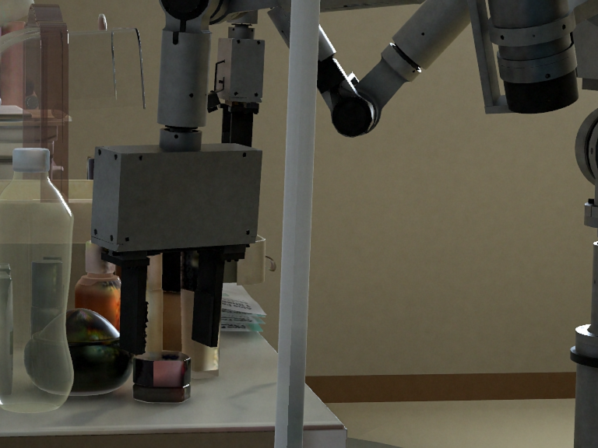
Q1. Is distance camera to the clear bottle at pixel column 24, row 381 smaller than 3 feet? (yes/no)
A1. No

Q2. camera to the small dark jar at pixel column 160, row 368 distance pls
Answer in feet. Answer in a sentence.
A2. The distance between the lens and the small dark jar at pixel column 160, row 368 is 5.1 feet.

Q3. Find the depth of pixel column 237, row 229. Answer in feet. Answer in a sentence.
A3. Pixel column 237, row 229 appears at a camera distance of 5.2 feet.

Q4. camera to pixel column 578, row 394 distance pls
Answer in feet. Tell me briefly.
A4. The depth of pixel column 578, row 394 is 7.0 feet.

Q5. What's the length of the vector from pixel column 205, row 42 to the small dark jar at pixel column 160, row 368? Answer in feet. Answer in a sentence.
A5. The estimated distance from the small dark jar at pixel column 160, row 368 to pixel column 205, row 42 is 0.9 feet.

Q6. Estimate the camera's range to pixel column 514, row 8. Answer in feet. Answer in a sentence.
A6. The estimated depth of pixel column 514, row 8 from the camera is 4.7 feet.

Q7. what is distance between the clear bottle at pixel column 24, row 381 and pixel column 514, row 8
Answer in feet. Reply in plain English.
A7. Straight-line distance, the clear bottle at pixel column 24, row 381 to pixel column 514, row 8: 1.6 feet.

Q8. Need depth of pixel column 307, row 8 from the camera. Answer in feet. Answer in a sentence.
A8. Looking through the camera, pixel column 307, row 8 is about 3.4 feet away.

